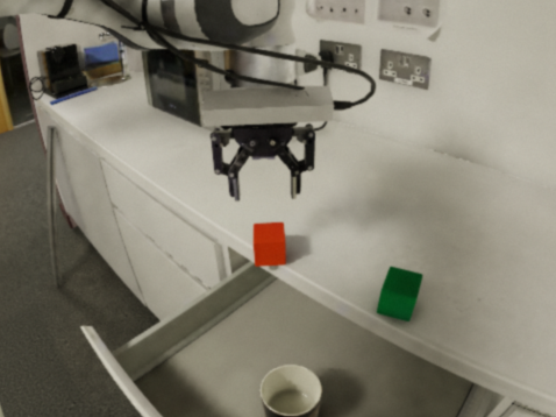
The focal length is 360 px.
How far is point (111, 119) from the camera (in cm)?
118.3
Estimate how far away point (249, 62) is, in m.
0.390
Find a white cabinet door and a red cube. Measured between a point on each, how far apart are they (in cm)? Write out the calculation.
White cabinet door: pixel (91, 175), depth ~ 118.3 cm
Red cube: pixel (273, 238), depth ~ 54.0 cm
Offset in the image plane ~ 70.7 cm
Depth offset = 118.3 - 54.0 = 64.3 cm
Distance = sqrt(offset in the image plane**2 + depth offset**2) = sqrt(70.7**2 + 64.3**2) = 95.6 cm
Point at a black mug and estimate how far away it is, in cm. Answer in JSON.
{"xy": [279, 398], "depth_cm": 51.4}
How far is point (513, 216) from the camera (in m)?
0.648
